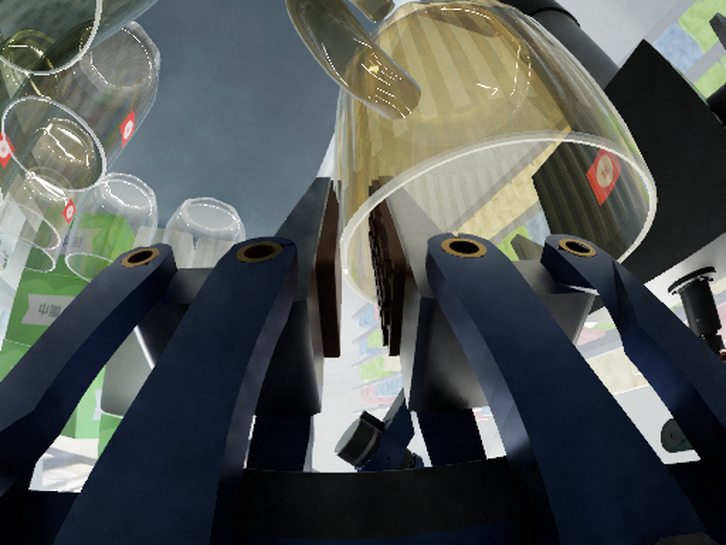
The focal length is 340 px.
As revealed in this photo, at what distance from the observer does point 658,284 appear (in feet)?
0.922

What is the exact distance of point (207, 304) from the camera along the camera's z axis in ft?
0.103

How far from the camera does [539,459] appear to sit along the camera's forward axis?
0.017 m

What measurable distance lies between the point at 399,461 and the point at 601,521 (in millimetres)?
537

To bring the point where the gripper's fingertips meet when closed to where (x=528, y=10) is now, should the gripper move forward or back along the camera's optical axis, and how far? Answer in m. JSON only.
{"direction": "forward", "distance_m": 0.371}

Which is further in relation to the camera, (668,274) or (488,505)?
(668,274)

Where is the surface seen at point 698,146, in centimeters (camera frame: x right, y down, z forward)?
(32.7, -12.2, 20.2)

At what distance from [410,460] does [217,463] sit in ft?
1.812

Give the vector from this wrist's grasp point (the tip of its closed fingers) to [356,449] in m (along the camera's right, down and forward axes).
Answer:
(-0.007, 0.284, 0.368)

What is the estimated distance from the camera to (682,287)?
27.2 centimetres

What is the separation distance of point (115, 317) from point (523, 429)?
4.0 cm

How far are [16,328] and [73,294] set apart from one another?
3.35 inches

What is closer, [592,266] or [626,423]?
[626,423]

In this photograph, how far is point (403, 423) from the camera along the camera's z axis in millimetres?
513

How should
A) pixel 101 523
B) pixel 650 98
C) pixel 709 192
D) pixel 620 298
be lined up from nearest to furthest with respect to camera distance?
pixel 101 523 < pixel 620 298 < pixel 709 192 < pixel 650 98

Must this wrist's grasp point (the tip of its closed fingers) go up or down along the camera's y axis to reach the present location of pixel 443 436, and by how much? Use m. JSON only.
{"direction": "down", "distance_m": 0.043}

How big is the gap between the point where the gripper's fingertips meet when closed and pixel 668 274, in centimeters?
36.0

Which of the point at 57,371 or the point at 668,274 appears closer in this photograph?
the point at 57,371

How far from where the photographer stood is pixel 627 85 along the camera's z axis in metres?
0.281

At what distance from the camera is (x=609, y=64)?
1.180 ft

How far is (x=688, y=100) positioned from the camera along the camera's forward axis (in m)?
0.202

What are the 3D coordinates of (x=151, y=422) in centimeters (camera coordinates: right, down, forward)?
(-1.4, 1.0, 1.9)

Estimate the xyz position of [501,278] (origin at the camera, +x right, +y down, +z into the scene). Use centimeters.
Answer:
(1.5, 0.1, 3.5)

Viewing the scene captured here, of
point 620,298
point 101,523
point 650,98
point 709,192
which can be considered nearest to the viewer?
point 101,523

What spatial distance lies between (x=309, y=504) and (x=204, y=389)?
11mm

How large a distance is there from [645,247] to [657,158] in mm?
99

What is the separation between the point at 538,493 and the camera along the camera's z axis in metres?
0.015
